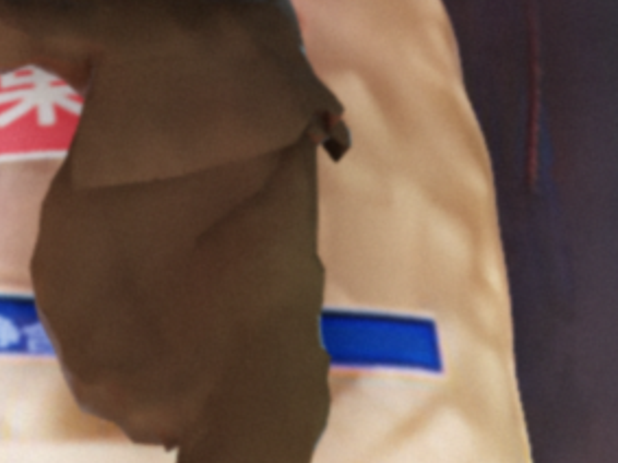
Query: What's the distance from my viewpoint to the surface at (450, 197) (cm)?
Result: Its depth is about 22.1 centimetres.
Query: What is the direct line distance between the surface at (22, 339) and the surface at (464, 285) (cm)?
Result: I get 8.1 centimetres.
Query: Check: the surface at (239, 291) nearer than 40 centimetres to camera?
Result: Yes
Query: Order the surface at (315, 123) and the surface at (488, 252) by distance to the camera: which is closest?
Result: The surface at (315, 123) is closer.
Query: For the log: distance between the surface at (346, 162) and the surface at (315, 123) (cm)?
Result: I'd say 3.5 centimetres.
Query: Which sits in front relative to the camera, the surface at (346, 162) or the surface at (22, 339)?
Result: I'd say the surface at (22, 339).
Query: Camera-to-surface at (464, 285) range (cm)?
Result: Its depth is about 20.8 centimetres.
